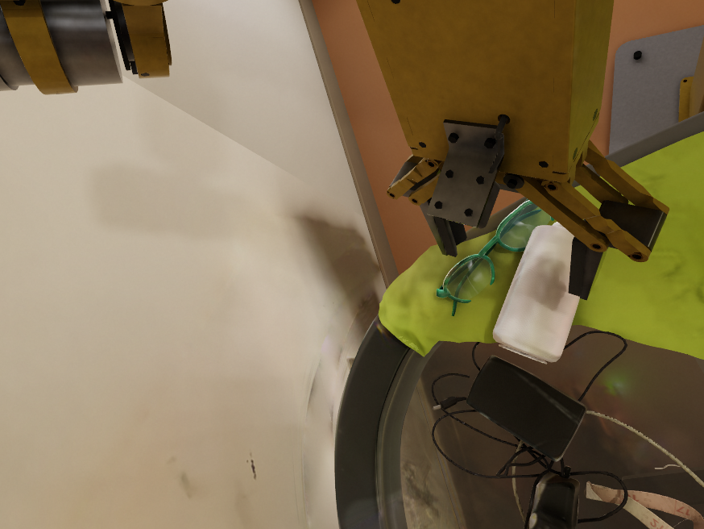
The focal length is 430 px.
1. Camera distance of the green eyeglasses located at (456, 288)?
A. 0.429 metres B. 0.262 metres
A
2. Estimate how far the white cable located at (619, 422) lies from the black power adapter located at (540, 402) in the physical scene.
A. 0.062 metres B. 0.013 metres C. 0.134 metres D. 0.029 metres
A
3. Is the point at (423, 344) further away from the camera than the point at (603, 331)?
A. No B. Yes
B
4. Quick one: the point at (538, 198) or the black power adapter located at (540, 402), which is farther out from the camera?
A. the black power adapter located at (540, 402) B. the point at (538, 198)
A
5. Would you say the point at (685, 291) or the point at (306, 8) is farther from the camera?
A. the point at (685, 291) B. the point at (306, 8)
B
6. Relative to the camera, is the white cable located at (619, 422) farther off than the point at (312, 50)?
A. Yes B. No
B
7. depth from camera for the point at (345, 144)
A. 1.365 metres B. 3.302 metres C. 2.123 metres
A
